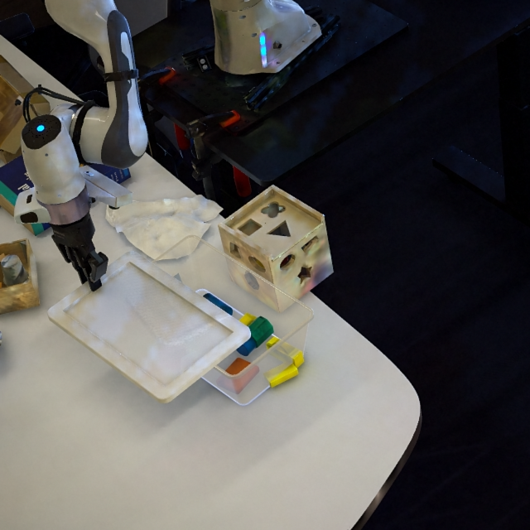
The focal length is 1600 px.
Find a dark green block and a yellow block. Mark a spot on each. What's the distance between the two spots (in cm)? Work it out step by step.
Dark green block: pixel (262, 330), depth: about 286.0 cm
Yellow block: pixel (286, 374), depth: about 280.0 cm
Offset in the image plane: about 8.7 cm
Depth offset = 286.0 - 280.0 = 6.0 cm
Total distance = sqrt(offset in the image plane^2 + depth offset^2) = sqrt(8.7^2 + 6.0^2) = 10.6 cm
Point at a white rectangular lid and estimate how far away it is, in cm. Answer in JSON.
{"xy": [118, 318], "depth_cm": 279.5}
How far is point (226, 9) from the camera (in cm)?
306.3
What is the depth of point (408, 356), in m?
3.827
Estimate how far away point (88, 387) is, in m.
2.873
